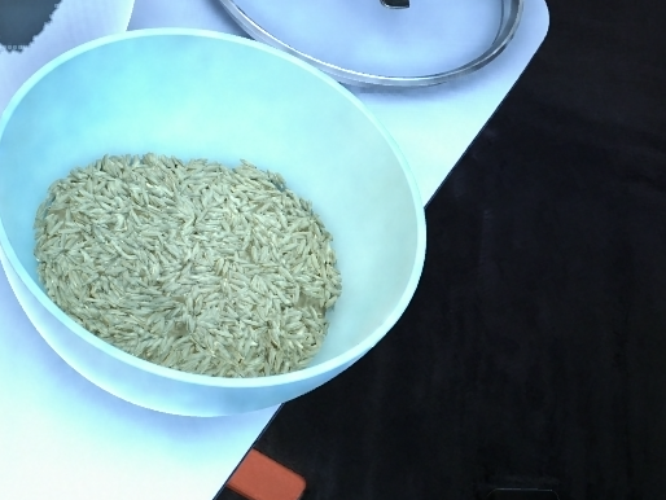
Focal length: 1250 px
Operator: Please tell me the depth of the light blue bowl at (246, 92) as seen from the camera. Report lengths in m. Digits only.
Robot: 0.48
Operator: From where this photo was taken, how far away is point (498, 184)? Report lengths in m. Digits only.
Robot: 1.44
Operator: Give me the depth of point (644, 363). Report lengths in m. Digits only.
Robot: 1.34
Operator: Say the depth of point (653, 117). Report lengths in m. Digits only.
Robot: 1.58
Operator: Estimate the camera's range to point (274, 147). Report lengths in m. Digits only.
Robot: 0.49
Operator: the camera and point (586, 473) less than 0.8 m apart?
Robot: no
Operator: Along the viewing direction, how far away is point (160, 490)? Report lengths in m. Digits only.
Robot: 0.43
